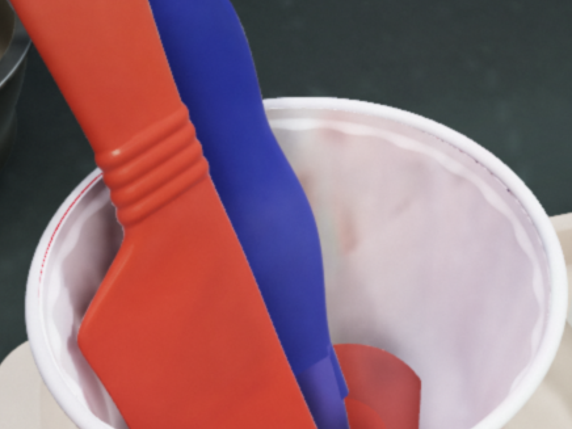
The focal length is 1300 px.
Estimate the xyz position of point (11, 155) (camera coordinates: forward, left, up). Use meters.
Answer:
(0.430, 0.090, 0.019)

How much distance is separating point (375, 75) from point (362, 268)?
16.8 centimetres

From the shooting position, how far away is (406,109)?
0.446 metres

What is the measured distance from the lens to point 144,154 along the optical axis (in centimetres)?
24.3

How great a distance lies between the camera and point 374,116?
27.5 cm

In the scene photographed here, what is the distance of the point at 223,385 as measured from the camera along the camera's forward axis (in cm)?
26.7

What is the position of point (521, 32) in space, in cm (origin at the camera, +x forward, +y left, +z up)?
(47.5, -8.7, 6.7)

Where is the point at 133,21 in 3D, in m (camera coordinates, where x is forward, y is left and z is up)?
(0.236, 0.028, 0.035)

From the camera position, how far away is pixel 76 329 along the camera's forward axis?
0.258m

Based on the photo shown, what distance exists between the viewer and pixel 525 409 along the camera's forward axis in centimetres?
35.5

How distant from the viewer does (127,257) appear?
247 millimetres

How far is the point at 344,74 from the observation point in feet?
1.503

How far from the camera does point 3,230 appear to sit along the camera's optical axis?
0.407m
